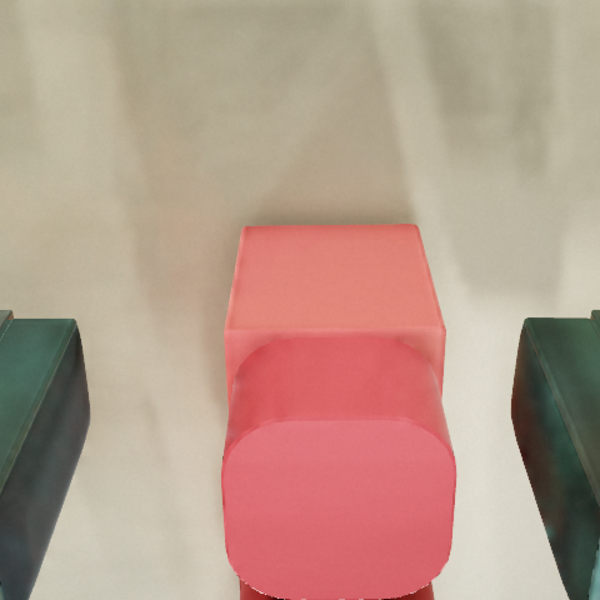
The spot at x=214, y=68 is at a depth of 15.1 cm.
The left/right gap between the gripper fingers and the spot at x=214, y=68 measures 1.4 cm to the left.
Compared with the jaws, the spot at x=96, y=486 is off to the left.
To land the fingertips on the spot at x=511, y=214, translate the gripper 3.7 cm to the right, 1.5 cm up and 1.5 cm forward.
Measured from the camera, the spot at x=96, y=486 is 18.8 cm away.
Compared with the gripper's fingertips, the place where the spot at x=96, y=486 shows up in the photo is lower.
